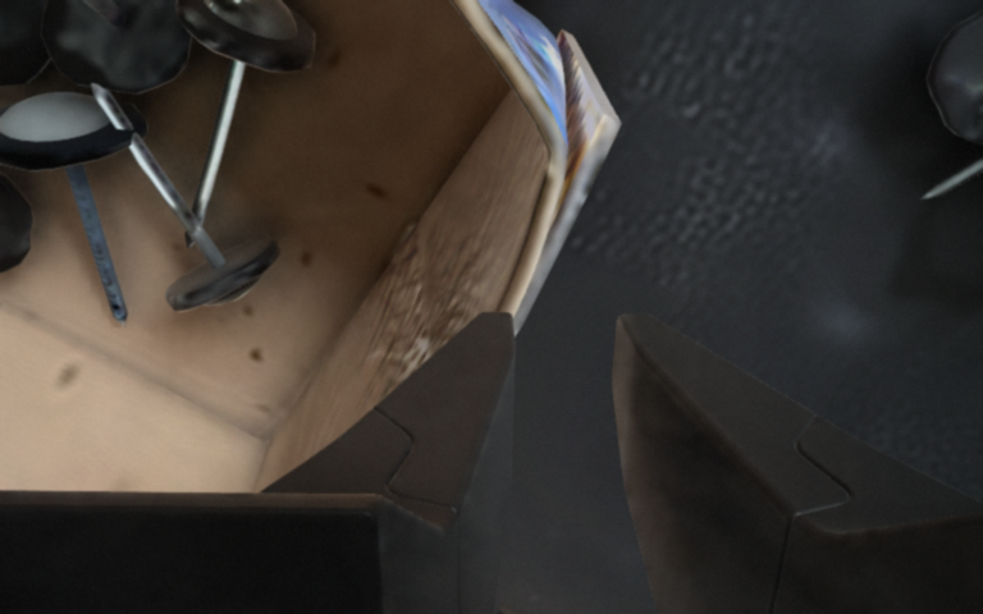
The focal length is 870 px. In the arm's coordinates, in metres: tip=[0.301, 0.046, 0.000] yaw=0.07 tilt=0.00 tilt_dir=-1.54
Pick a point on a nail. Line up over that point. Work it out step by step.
Nail: at (45, 128)
Going straight down, the gripper lands at: (533, 152)
Error right in the picture ≈ -0.095 m
Error up in the picture ≈ 0.011 m
Picture right, in the arm's axes = (cos(yaw), sin(yaw)) = (cos(0.07), sin(0.07)) = (0.998, 0.070)
Picture up, in the arm's axes = (-sin(yaw), cos(yaw)) = (-0.070, 0.998)
Move = error right · picture right + error up · picture up = -0.095 · (0.998, 0.070) + 0.011 · (-0.070, 0.998) = (-0.096, 0.004) m
Goal = tip + move = (0.301, 0.046) + (-0.096, 0.004) = (0.205, 0.050) m
Distance to move = √((-0.096)² + 0.004²) = 0.096 m
Lined up before the move (within 0.02 m)? 0.096 ≥ 0.02, so no
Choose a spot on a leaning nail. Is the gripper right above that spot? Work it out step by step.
Leaning nail: at (205, 289)
Going straight down, the gripper lands at: (533, 152)
Error right in the picture ≈ -0.068 m
Error up in the picture ≈ -0.021 m
Picture right, in the arm's axes = (cos(yaw), sin(yaw)) = (cos(0.07), sin(0.07)) = (0.998, 0.070)
Picture up, in the arm's axes = (-sin(yaw), cos(yaw)) = (-0.070, 0.998)
Move = error right · picture right + error up · picture up = -0.068 · (0.998, 0.070) + (-0.021) · (-0.070, 0.998) = (-0.066, -0.026) m
Goal = tip + move = (0.301, 0.046) + (-0.066, -0.026) = (0.235, 0.020) m
Distance to move = √((-0.066)² + (-0.026)²) = 0.071 m
Lined up (within 0.02 m)? 0.071 ≥ 0.02, so no
